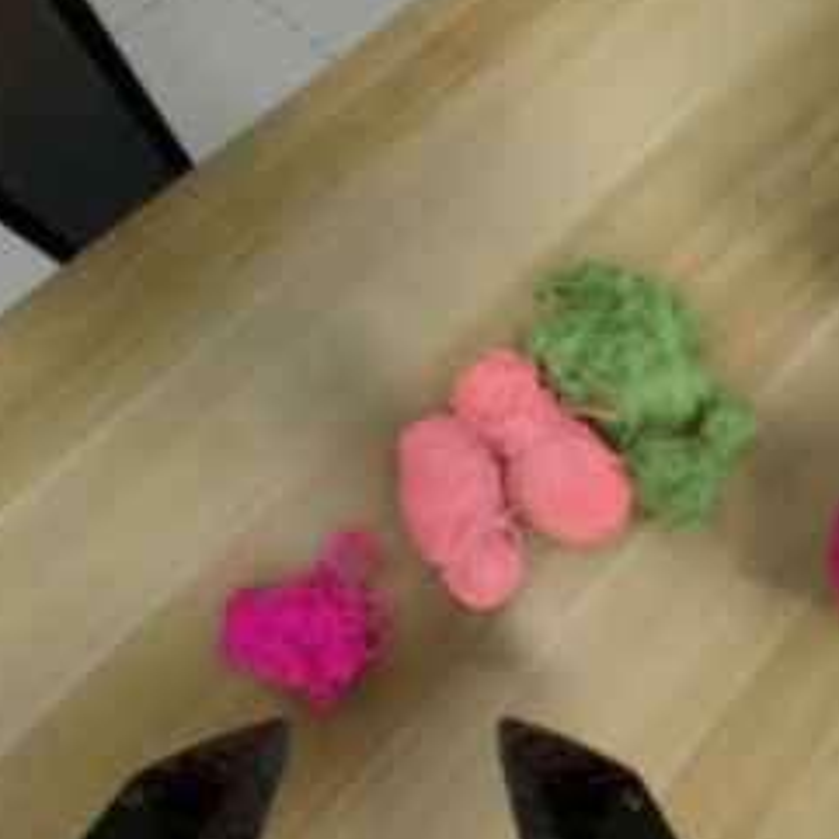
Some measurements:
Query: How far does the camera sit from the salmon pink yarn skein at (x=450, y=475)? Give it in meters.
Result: roughly 0.231m
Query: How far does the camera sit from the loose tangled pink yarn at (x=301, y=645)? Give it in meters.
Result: roughly 0.227m
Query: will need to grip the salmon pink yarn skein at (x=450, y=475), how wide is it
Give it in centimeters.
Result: roughly 4.6cm
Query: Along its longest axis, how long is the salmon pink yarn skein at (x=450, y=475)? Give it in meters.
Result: roughly 0.086m
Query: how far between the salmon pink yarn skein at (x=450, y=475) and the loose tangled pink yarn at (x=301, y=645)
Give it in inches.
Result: roughly 3.9in
